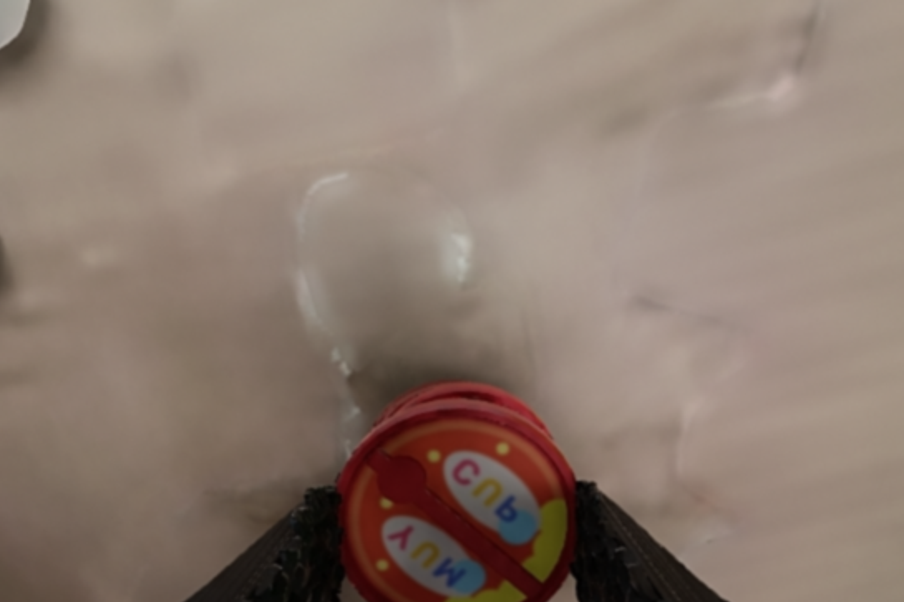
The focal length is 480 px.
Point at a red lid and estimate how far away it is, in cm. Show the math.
Position in the image: (450, 508)
Endpoints: (338, 523), (573, 511)
Size in the image = sqrt((573 - 338)**2 + (523 - 511)**2) = 235 px
Real size ~ 4.7 cm
Distance from the camera = focal length * real size / size in the image = 480 * 4.7 / 235 = 9.6 cm
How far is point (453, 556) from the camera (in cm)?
9.7
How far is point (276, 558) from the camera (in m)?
0.068
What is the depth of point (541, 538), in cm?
9.6
